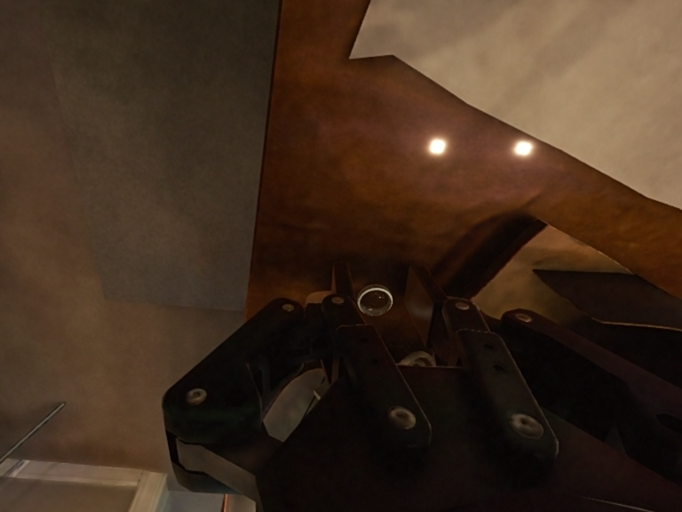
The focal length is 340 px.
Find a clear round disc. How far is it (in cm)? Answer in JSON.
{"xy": [373, 302], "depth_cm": 17.3}
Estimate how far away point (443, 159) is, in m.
0.146
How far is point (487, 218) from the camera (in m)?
0.158
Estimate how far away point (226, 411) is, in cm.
7.8
